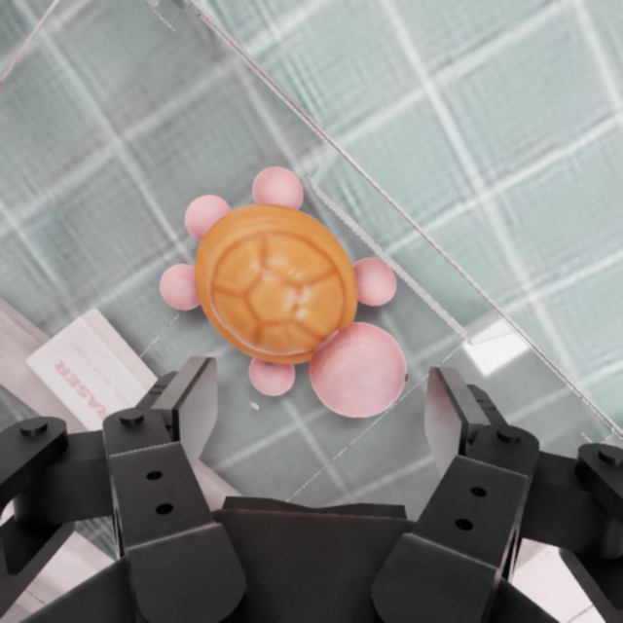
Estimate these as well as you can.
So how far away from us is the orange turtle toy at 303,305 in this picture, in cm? 14.2
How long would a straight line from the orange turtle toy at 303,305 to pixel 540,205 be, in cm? 8.7
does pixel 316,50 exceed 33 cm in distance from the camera no
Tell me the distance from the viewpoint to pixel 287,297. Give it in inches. 5.5
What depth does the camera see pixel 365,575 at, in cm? 7.1
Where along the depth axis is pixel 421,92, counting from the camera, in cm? 15.8
